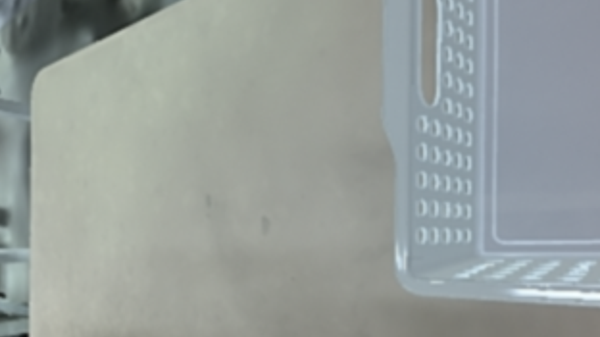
the surface at [124, 120] distance to camera:
45.1 cm
Distance (the surface at [124, 120], the surface at [375, 66]):
25.5 cm
relative depth the surface at [295, 116] wrt the surface at [500, 311]:
8.5 cm
farther from camera (the surface at [375, 66] vs the surface at [149, 247]):
The surface at [149, 247]
the surface at [106, 210] camera distance:
45.4 cm
the surface at [191, 301] range from camera:
37.4 cm
